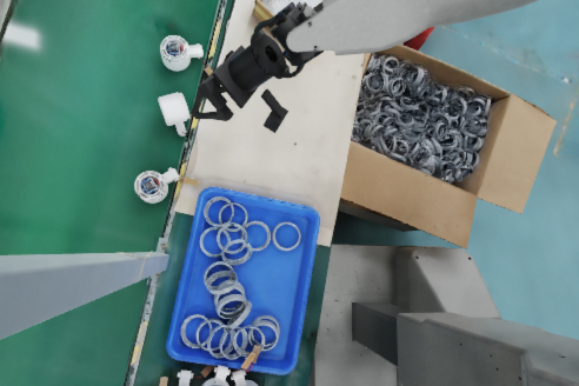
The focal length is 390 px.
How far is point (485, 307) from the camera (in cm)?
112.4
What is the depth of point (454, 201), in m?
1.18
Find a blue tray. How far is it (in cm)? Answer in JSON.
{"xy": [275, 273], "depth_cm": 78.8}
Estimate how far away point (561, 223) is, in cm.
174.7
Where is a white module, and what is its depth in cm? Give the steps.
Pixel: (173, 111)
Endpoints: (169, 94), (183, 136)
Apparent span = √((183 − 169)² + (136 − 94)²) = 44 px
True span ≈ 8.5 cm
Depth = focal length × true span / apparent span = 390 × 8.5 / 44 = 75.3 cm
